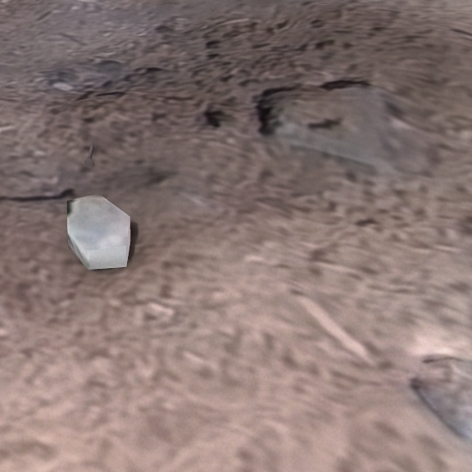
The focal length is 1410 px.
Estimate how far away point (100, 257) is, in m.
0.723
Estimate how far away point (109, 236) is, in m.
0.726
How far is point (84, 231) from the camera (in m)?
0.731
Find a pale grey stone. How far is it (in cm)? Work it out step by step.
Pixel: (109, 237)
Edge pixels: (68, 231), (130, 231)
Apparent size = 130 - 68 = 62 px
Actual size ≈ 3.3 cm
Depth = focal length * actual size / apparent size = 1410 * 3.3 / 62 = 75.0 cm
